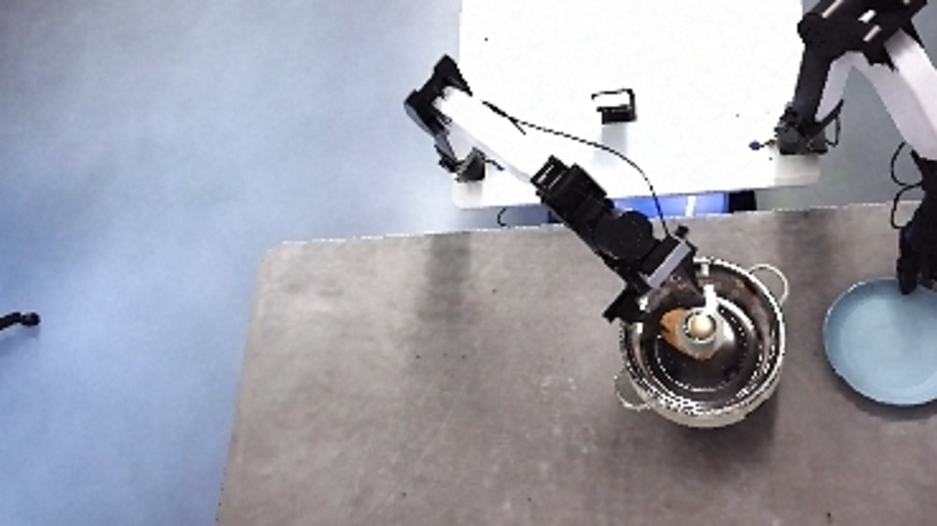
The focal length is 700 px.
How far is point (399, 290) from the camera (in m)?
1.340
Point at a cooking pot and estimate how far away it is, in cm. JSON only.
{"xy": [712, 418], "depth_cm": 100.6}
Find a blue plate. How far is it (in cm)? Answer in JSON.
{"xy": [857, 339], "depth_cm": 109.5}
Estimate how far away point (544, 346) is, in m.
1.228
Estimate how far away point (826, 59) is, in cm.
92.0
